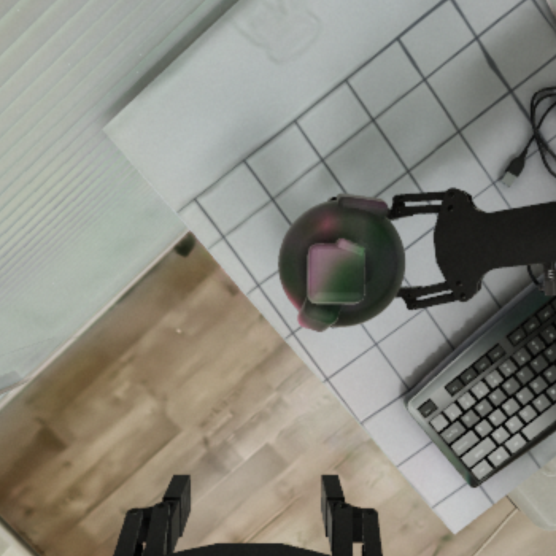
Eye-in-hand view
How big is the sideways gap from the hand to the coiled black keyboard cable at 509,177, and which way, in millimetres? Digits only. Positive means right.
263
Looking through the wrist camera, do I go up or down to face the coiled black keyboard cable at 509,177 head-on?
up
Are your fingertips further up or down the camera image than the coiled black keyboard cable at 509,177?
down
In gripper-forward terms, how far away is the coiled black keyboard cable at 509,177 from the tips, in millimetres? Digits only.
278
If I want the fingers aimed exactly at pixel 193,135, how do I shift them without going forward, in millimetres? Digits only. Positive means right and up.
[-82, 248]
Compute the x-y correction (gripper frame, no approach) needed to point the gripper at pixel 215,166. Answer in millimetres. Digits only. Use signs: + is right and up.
[-58, 216]
